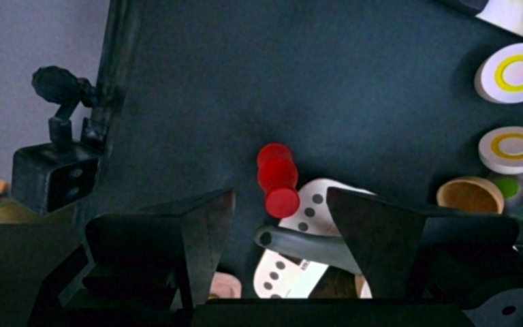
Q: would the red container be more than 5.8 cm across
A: nope
